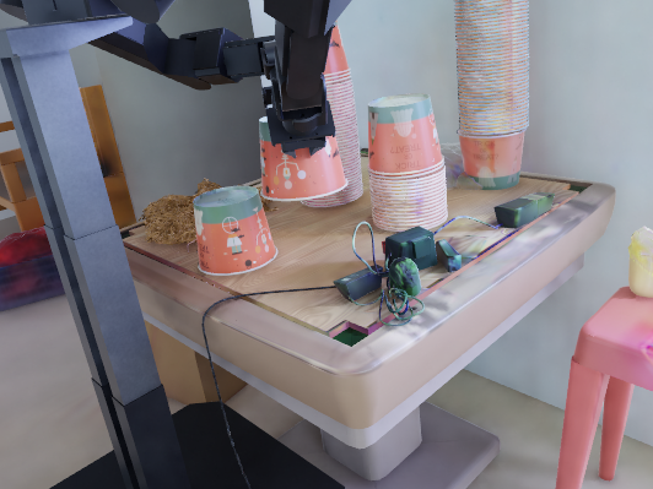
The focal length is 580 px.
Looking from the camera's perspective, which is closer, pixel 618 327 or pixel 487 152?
pixel 618 327

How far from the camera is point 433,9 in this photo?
1605mm

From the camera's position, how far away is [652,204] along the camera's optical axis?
136.8cm

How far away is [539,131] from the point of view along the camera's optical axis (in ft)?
4.95

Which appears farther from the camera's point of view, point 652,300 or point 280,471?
point 280,471

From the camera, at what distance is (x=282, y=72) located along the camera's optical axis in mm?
734

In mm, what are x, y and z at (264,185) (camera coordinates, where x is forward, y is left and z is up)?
(1054, 112, 107)

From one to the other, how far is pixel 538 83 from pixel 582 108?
0.424 feet

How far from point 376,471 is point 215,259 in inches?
29.84

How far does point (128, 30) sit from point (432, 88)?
891 millimetres

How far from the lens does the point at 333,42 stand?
130.2 centimetres

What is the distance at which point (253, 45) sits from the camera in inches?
47.57

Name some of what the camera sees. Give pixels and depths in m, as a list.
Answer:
- orange paper cup (251, 245): 1.128 m

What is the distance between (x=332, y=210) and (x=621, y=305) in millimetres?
664

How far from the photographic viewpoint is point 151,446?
111.9cm

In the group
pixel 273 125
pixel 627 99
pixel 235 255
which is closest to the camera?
pixel 273 125

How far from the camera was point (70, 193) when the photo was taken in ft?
3.02

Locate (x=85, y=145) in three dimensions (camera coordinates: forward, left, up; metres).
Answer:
(0.921, 0.381, 0.157)
